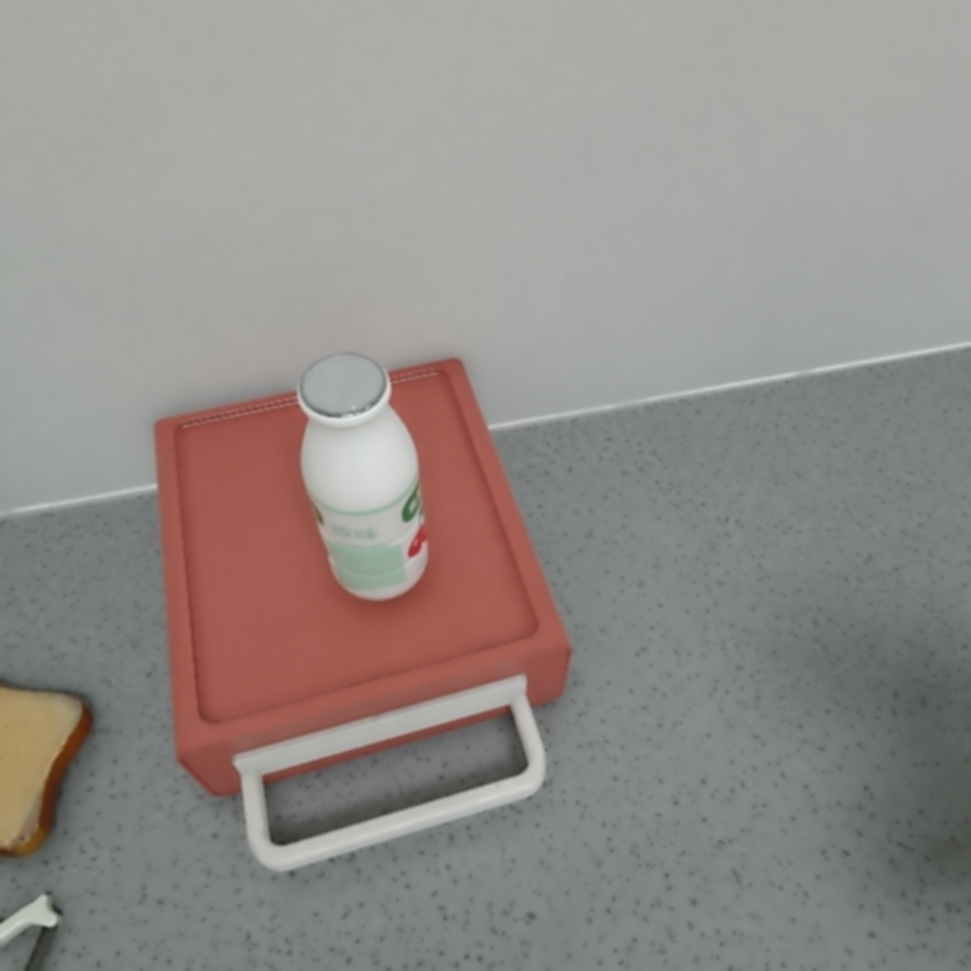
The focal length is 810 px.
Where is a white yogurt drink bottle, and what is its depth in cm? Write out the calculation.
Position in the image: (339, 452)
Opposite edges: (306, 490), (417, 462)
Size in pixels = sqrt((417 - 306)^2 + (490 - 462)^2) = 114 px
Real size: about 4.9 cm
Depth = focal length * real size / size in pixels = 810 * 4.9 / 114 = 34.8 cm
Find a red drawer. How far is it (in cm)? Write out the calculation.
Position in the image: (342, 666)
Opposite edges: (168, 656), (544, 577)
Size in pixels = sqrt((544 - 168)^2 + (656 - 577)^2) = 384 px
Real size: about 19.3 cm
Depth = focal length * real size / size in pixels = 810 * 19.3 / 384 = 40.7 cm
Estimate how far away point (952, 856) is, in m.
0.419
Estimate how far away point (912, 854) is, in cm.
41.9
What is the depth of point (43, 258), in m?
0.398
